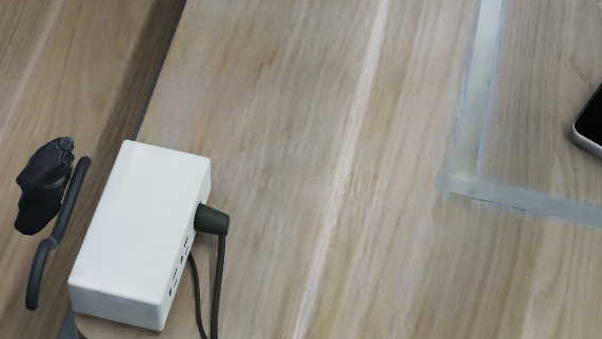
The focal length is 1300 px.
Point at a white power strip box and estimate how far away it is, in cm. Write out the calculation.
Pixel: (132, 219)
Opposite edges: (110, 320), (168, 149)
Size in the image = √((168 - 110)² + (320 - 149)²) = 181 px
Real size ≈ 14.3 cm
Distance = focal length · real size / size in the image = 1300 · 14.3 / 181 = 102.7 cm
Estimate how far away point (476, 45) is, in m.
1.161
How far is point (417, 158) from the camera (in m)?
1.088
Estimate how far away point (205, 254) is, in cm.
102.6
